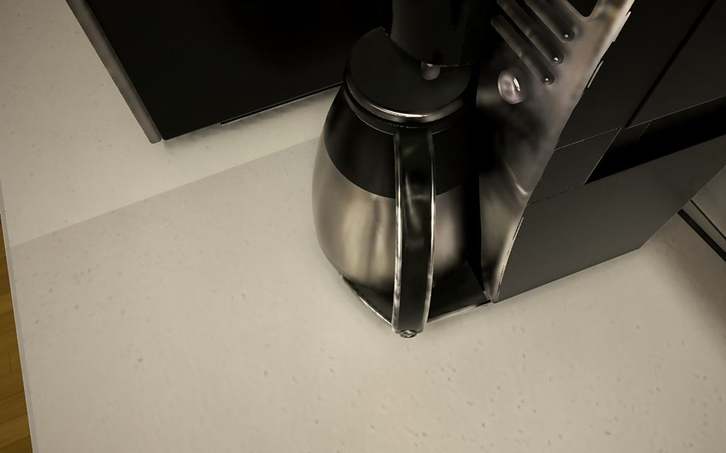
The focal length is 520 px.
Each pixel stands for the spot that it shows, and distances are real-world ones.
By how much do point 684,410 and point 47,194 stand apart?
0.616 metres

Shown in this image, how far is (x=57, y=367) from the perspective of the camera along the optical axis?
1.444 feet

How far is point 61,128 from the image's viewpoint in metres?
0.565

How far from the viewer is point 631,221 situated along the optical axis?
40.0 centimetres

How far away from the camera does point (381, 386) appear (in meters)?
0.431

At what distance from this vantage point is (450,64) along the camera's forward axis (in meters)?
0.280

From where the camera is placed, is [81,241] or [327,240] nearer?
[327,240]

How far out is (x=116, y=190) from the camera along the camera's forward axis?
1.726 feet

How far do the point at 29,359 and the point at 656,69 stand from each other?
19.72 inches

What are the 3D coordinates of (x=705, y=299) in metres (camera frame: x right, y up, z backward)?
(0.307, -0.065, -0.466)

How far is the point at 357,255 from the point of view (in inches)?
16.08

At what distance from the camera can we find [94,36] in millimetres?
401

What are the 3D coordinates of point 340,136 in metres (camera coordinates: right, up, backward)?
(-0.015, 0.060, -0.346)

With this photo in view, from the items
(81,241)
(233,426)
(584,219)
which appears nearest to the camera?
(584,219)

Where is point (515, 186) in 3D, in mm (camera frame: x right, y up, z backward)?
(85, 22, -290)

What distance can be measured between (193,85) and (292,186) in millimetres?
132

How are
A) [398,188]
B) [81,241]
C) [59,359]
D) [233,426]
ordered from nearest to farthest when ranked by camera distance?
[398,188] < [233,426] < [59,359] < [81,241]

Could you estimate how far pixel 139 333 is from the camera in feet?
1.490

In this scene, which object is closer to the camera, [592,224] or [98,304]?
[592,224]

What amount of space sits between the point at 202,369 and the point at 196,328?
0.038 metres

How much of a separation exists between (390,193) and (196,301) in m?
0.227

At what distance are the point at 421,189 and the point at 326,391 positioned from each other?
0.216 m

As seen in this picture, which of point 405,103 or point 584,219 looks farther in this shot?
point 584,219
